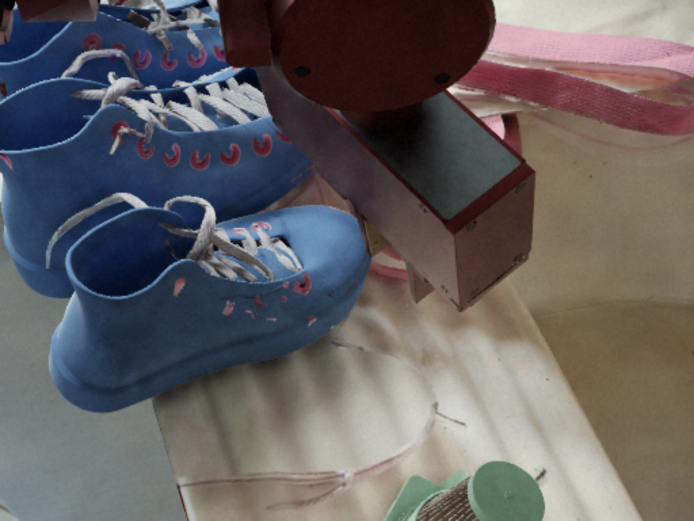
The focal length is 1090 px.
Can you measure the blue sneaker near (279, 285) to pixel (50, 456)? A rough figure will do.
48 cm
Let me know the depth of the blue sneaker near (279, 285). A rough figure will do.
62 cm
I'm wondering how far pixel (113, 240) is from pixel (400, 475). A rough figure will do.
22 cm
